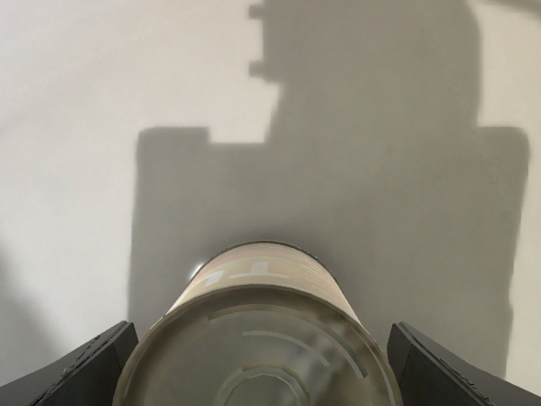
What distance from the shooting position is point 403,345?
0.439 ft

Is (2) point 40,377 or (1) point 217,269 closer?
(2) point 40,377

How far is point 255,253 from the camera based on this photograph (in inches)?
6.25

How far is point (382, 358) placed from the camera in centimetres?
10.8

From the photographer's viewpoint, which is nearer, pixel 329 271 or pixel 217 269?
pixel 217 269

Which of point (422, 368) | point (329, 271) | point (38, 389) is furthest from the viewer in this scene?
point (329, 271)

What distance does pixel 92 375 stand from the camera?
0.114m

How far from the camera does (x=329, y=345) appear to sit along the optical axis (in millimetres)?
112

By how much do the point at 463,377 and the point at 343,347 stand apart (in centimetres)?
2.1

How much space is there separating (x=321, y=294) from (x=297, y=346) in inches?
0.47

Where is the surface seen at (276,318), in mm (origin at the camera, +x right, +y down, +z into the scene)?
(1, 21, 111)

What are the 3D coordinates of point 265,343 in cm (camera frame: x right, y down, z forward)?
(-0.1, 2.6, 11.2)

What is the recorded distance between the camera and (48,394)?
9.4cm

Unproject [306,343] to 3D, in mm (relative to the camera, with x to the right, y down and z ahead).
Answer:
(7, 26, 112)

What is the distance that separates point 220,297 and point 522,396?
0.173ft

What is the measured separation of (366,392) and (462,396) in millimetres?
19

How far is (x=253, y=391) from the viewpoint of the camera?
0.113 meters

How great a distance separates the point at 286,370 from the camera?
0.110 meters

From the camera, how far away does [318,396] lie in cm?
11.3

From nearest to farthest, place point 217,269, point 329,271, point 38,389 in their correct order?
point 38,389 < point 217,269 < point 329,271

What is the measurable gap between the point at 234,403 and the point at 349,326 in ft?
0.085

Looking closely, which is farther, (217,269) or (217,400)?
(217,269)
